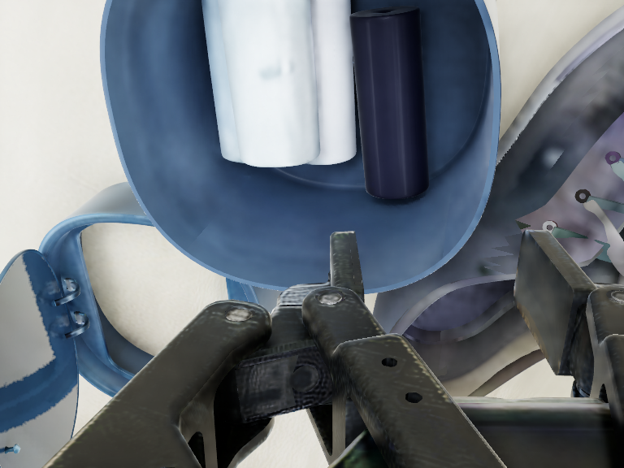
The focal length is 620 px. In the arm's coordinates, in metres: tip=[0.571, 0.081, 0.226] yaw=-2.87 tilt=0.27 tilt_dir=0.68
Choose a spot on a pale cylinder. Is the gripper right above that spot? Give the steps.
Pale cylinder: pixel (257, 64)
Where the gripper would land: (460, 115)
Offset right in the picture ≈ -0.076 m
Offset up in the picture ≈ 0.033 m
Picture right, in the arm's axes = (cos(yaw), sin(yaw)) = (cos(-2.87), sin(-2.87)) = (-0.963, -0.268)
Picture up, in the arm's axes = (-sin(yaw), cos(yaw)) = (0.268, -0.963)
Move = offset right * picture right + offset up * picture up = -0.076 * (-0.963, -0.268) + 0.033 * (0.268, -0.963) = (0.082, -0.011) m
Target = tip + move = (0.571, 0.081) + (0.082, -0.011) = (0.653, 0.070) m
Length of the move = sqrt(0.082^2 + (-0.011)^2) = 0.083 m
Lined up (within 0.02 m)? 0.083 >= 0.02, so no
